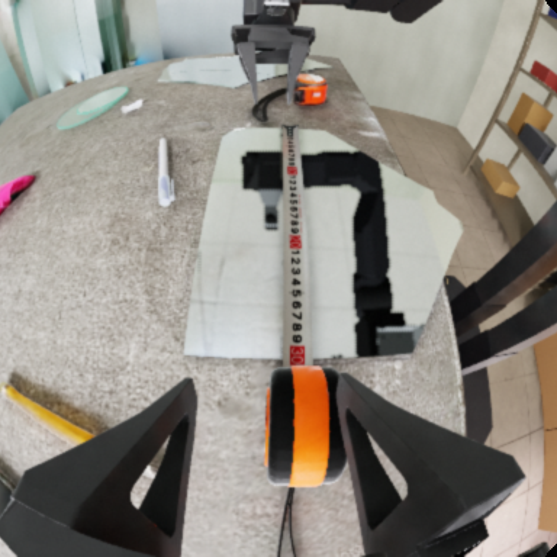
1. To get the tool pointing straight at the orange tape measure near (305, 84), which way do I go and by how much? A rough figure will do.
Right: 7cm, then up: 24cm
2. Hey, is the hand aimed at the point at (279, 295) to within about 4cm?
Yes
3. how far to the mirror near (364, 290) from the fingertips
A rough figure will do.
14cm
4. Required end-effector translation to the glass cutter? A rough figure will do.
Left: 18cm, then down: 7cm, then forward: 2cm
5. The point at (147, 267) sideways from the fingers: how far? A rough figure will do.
Left: 10cm
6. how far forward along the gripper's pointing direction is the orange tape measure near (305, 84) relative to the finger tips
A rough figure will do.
35cm
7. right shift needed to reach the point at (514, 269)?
Yes
